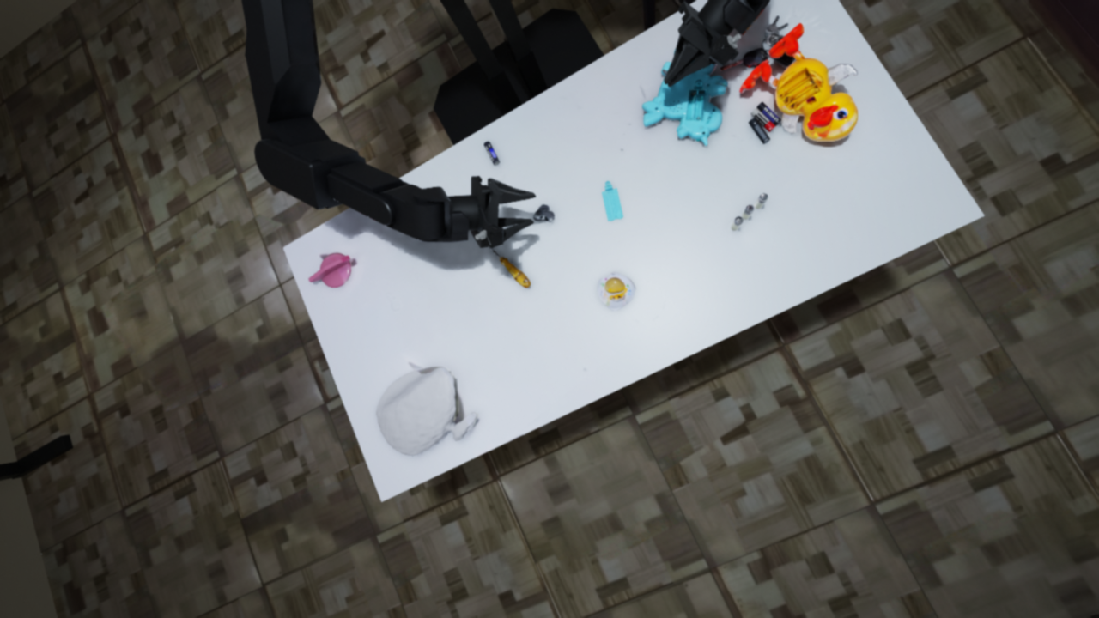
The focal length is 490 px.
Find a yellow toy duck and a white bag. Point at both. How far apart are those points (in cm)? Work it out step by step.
Yellow toy duck: at (800, 83), depth ~ 81.2 cm
White bag: at (402, 409), depth ~ 94.3 cm
Gap in the image plane ~ 90.9 cm
Depth gap = 94.3 - 81.2 = 13.1 cm
Straight-line distance = sqrt(gap in the image plane**2 + depth gap**2) = sqrt(90.9**2 + 13.1**2) = 91.8 cm
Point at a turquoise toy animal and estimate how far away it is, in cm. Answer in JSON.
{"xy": [694, 103], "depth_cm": 90.2}
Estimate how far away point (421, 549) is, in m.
1.918
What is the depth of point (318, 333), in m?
1.047
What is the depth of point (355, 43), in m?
2.177
